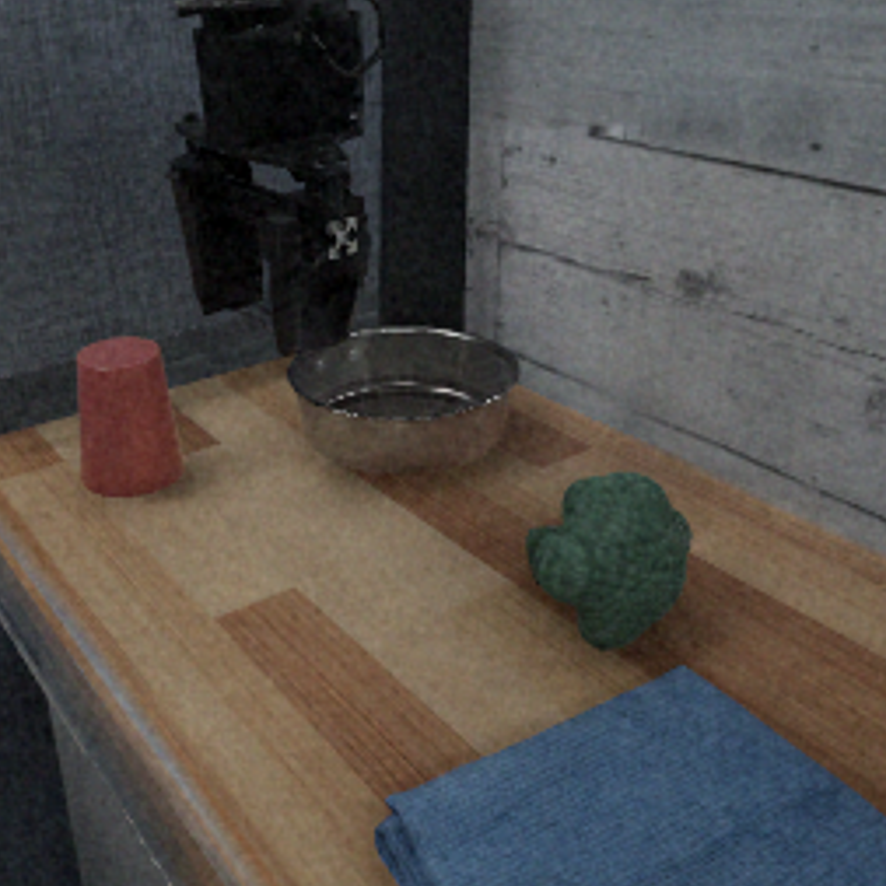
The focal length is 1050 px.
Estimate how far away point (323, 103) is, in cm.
33.5
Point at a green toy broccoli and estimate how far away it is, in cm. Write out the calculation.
Location: (642, 572)
Endpoints: (564, 493), (665, 615)
Span in the image = sqrt((665 - 564)**2 + (615 - 493)**2) = 158 px
Real span ~ 4.6 cm
Distance = focal length * real span / span in the image = 1050 * 4.6 / 158 = 30.6 cm
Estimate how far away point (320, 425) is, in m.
0.42
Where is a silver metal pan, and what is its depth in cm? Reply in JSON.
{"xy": [418, 400], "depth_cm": 47.6}
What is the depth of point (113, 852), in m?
0.42
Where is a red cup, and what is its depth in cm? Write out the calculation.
Location: (106, 379)
Endpoints: (125, 336), (134, 496)
Span in the image = sqrt((134 - 125)**2 + (496 - 336)**2) = 160 px
Real span ~ 6.3 cm
Distance = focal length * real span / span in the image = 1050 * 6.3 / 160 = 41.3 cm
